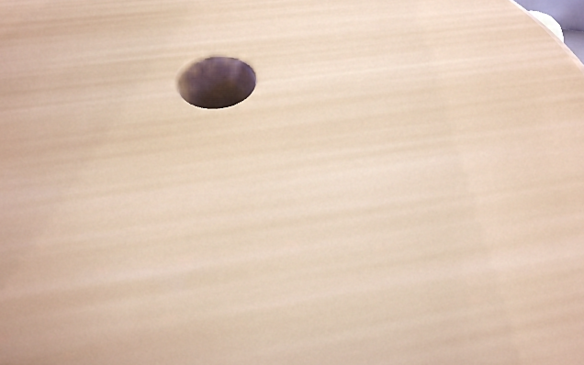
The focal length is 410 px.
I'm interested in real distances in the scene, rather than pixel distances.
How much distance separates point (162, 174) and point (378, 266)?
0.079 ft

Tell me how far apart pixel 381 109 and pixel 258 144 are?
16 millimetres

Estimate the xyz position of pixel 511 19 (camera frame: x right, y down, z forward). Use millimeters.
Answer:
(33, -25, 62)

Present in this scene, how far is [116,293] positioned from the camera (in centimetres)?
3.6

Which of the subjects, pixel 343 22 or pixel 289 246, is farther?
pixel 343 22

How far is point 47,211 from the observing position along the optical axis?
0.041m

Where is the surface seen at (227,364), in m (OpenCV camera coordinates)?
(-0.005, 0.014, 0.033)

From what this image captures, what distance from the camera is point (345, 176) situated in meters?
0.044

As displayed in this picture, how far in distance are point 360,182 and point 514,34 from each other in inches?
1.45

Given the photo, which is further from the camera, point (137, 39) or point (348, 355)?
point (137, 39)

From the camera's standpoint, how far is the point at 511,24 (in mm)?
61

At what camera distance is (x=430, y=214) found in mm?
41

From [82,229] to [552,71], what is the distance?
60 millimetres

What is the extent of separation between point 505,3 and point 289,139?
0.045 meters

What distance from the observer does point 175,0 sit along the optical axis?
0.063m

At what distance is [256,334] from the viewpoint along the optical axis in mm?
34

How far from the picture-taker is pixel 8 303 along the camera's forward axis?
3.5 centimetres

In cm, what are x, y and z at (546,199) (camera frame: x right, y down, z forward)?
(2.6, 0.2, 4.3)

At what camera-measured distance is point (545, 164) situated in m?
0.045
